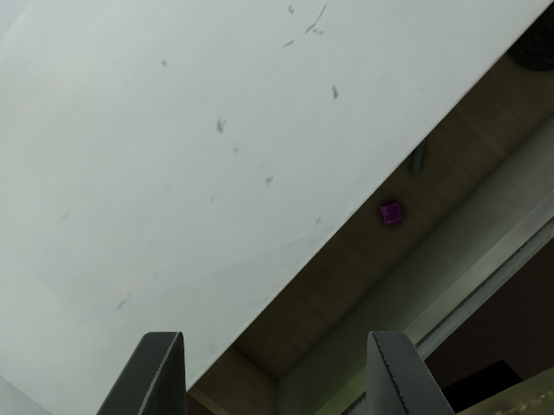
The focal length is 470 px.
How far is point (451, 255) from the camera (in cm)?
46.8
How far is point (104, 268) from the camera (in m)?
0.308
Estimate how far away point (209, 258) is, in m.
0.307
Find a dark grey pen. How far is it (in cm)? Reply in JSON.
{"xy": [415, 162], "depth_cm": 52.4}
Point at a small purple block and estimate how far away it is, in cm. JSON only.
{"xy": [390, 209], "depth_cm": 53.3}
